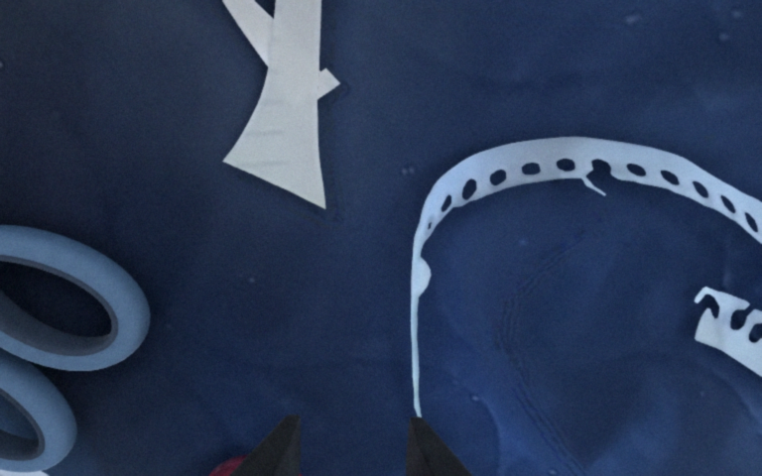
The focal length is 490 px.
Q: Is the small paper scrap at column 250, row 11 left or right of the gripper, and by how much in inches? A rough figure will do. Return JSON. Count left as positive.
A: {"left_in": 1}
Q: Sideways and up-down adjustment to point the claw at the blue handled scissors in inches? A rough figure will do. Return JSON. Count left and down as positive.
A: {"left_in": 4, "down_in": 0}
Q: Checking alignment with the point at column 392, row 386: does the arm go left or right? Return JSON.
A: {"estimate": "right"}
Q: Report the curved perforated strip at column 431, row 210's offset above or below the gripper's aim line in the gripper frame. [inches] A rough figure will do. Return JSON. Positive means down.
A: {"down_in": -2}
Q: left/right distance from the fingertips to the short perforated strip at column 718, row 328
[inches] A rough figure will do. Return JSON. Positive means left.
A: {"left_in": -4}
Q: Suppose you drive the end effector forward by 3 inches. Would you still come up short of the paper scrap at column 288, row 127? Return JSON.
A: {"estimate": false}
Q: Tell me the horizontal and vertical moves to align the end effector with the point at column 120, row 328. [inches] A rough figure will do. Return JSON. Positive means left and down.
A: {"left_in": 3, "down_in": 0}
Q: to reach the point at column 270, row 171 the gripper should move how much each direction in its frame
[inches] A rough figure will do. Return JSON. Count left and down and forward as positive.
A: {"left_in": 1, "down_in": -2, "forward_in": 2}
